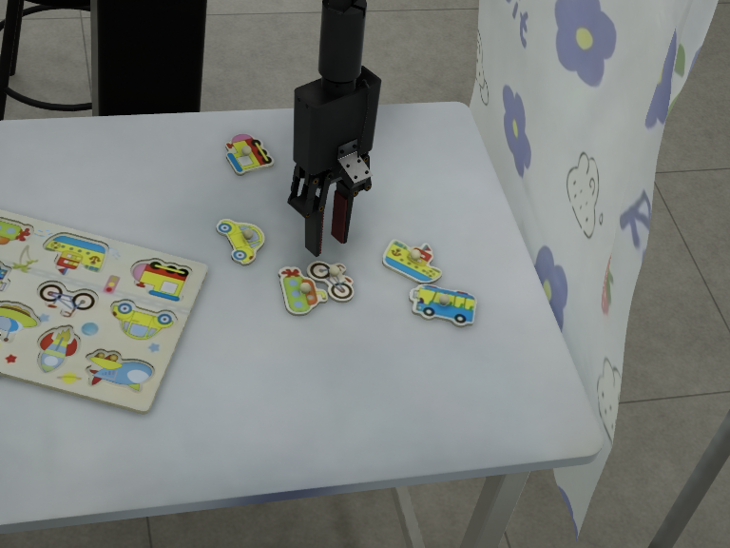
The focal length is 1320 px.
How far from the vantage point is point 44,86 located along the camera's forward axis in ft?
9.373

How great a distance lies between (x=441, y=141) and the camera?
180.6cm

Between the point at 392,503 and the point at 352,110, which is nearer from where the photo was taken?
the point at 352,110

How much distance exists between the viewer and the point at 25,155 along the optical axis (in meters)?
1.676

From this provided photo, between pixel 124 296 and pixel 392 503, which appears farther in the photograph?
pixel 392 503

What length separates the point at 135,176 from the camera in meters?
1.679

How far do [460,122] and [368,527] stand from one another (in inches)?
30.29

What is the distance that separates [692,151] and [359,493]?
4.089 feet

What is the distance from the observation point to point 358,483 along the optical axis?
1.422m

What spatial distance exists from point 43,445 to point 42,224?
31.6cm

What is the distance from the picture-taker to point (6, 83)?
2557 mm

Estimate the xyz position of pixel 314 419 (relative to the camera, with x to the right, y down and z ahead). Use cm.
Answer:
(-5.7, 16.2, 146.9)

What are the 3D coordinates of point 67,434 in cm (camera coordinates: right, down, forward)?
(-31.8, 17.1, 141.0)

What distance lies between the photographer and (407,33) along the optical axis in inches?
124.43

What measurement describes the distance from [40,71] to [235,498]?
174.1 cm

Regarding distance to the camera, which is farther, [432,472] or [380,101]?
[380,101]

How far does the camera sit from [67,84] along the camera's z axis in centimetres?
287.1
